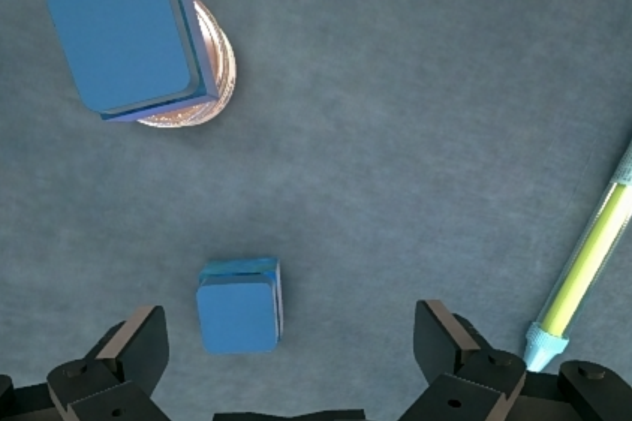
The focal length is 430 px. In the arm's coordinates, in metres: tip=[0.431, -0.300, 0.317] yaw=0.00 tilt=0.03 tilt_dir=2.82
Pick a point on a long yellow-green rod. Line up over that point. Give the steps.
Long yellow-green rod: pixel (569, 294)
Where the gripper would land: (298, 210)
Error right in the picture ≈ 0.226 m
Error up in the picture ≈ -0.067 m
Picture right, in the arm's axes = (cos(yaw), sin(yaw)) = (cos(0.00), sin(0.00)) = (1.000, 0.000)
Picture up, in the arm's axes = (-sin(yaw), cos(yaw)) = (0.000, 1.000)
Move = error right × picture right + error up × picture up = 0.226 × (1.000, 0.000) + (-0.067) × (0.000, 1.000) = (0.226, -0.067) m
Goal = tip + move = (0.431, -0.300) + (0.226, -0.067) = (0.657, -0.367) m
Length of the move = √(0.226² + (-0.067)²) = 0.236 m
Lined up already (within 0.02 m)? 0.236 ≥ 0.02, so no
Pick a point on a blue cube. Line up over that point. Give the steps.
Blue cube: pixel (160, 65)
Where the gripper would land: (298, 210)
Error right in the picture ≈ -0.067 m
Error up in the picture ≈ 0.097 m
Picture right, in the arm's axes = (cos(yaw), sin(yaw)) = (cos(0.00), sin(0.00)) = (1.000, 0.000)
Picture up, in the arm's axes = (-sin(yaw), cos(yaw)) = (0.000, 1.000)
Move = error right × picture right + error up × picture up = -0.067 × (1.000, 0.000) + 0.097 × (0.000, 1.000) = (-0.067, 0.097) m
Goal = tip + move = (0.431, -0.300) + (-0.067, 0.097) = (0.364, -0.203) m
Length of the move = √((-0.067)² + 0.097²) = 0.118 m
Lined up already (within 0.02 m)? 0.118 ≥ 0.02, so no
